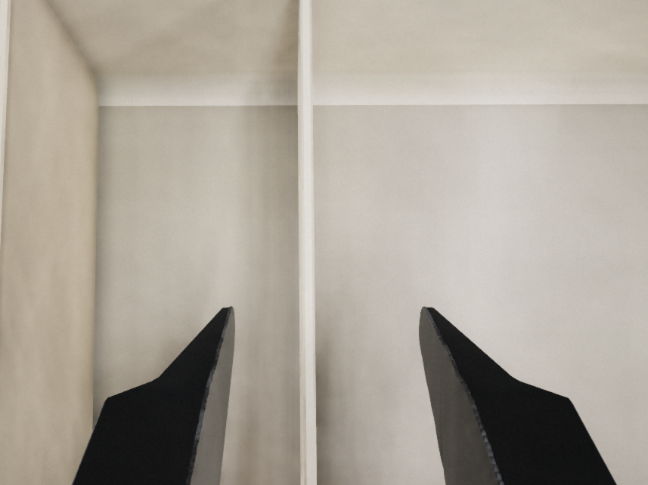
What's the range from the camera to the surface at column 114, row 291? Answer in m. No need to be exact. 0.17 m.
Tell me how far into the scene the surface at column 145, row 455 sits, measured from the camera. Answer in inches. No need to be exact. Its depth is about 3 in.
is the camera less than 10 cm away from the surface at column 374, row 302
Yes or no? No
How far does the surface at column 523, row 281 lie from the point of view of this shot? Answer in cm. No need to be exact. Around 17 cm.
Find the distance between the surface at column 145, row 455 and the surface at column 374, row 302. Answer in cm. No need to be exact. Around 10 cm.
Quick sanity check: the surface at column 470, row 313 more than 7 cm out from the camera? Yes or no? Yes
